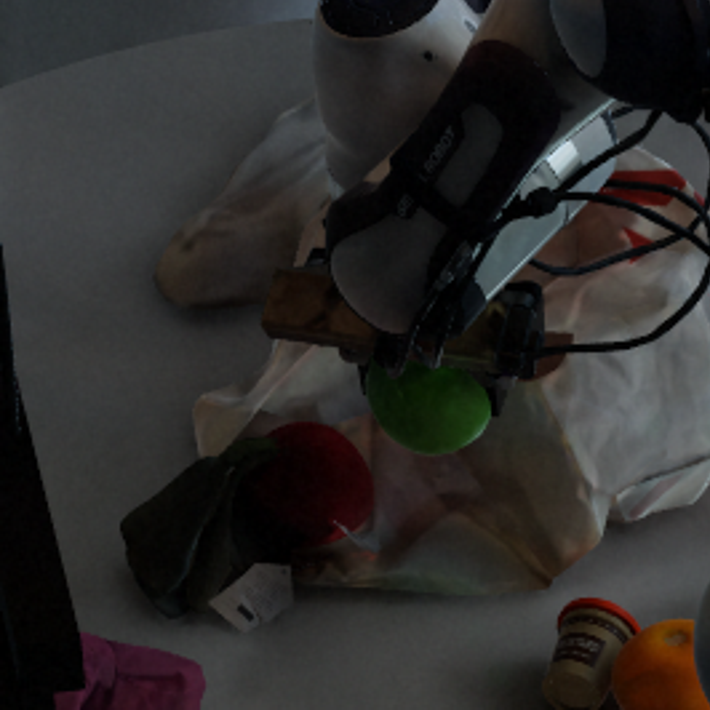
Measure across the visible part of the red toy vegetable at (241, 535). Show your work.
True span: about 15.2 cm
Opposite edges: (146, 596), (362, 458)
Span in pixels = sqrt((362 - 146)^2 + (596 - 458)^2) = 256 px
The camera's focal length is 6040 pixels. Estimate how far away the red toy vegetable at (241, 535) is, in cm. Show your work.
Depth = focal length * true span / span in pixels = 6040 * 15.2 / 256 = 358.6 cm
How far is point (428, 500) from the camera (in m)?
3.70
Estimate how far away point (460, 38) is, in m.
3.30
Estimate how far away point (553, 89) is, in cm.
311.3
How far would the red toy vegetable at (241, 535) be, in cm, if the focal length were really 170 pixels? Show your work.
Depth = focal length * true span / span in pixels = 170 * 15.2 / 256 = 10.1 cm
